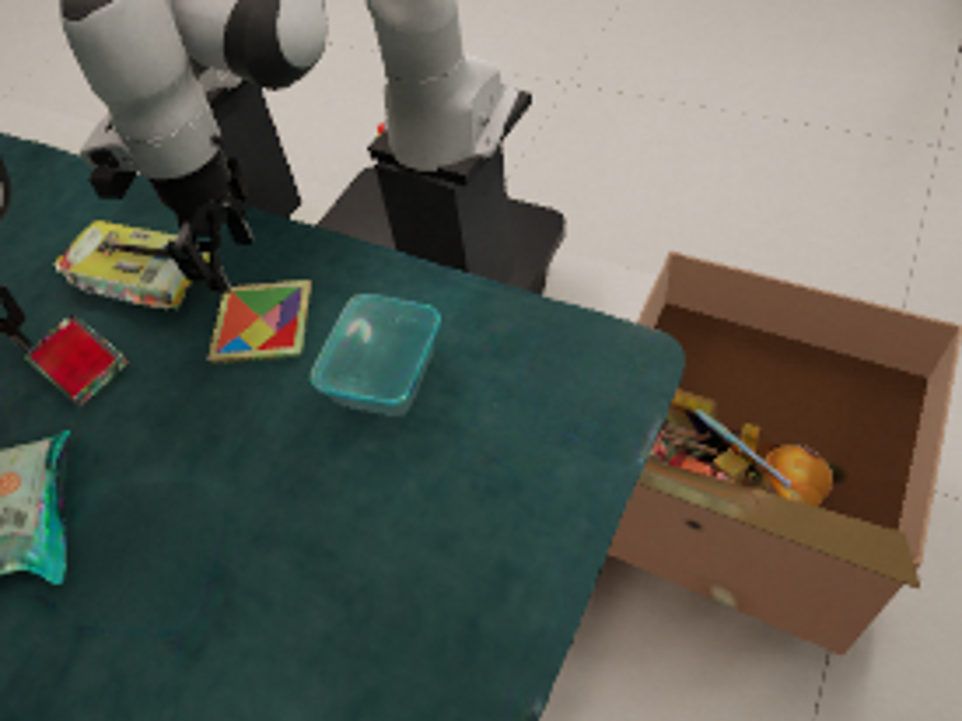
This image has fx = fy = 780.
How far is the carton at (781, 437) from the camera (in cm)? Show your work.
Physical size ≈ 57.1 cm
Edges: (738, 611), (818, 290)
Size in the image = √((818 − 738)² + (611 − 290)²) = 331 px
Distance from the camera = focal length × physical size / size in the image = 780 × 57.1 / 331 = 134.6 cm
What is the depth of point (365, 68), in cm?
268.4
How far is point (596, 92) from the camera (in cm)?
239.0
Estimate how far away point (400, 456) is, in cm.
85.3
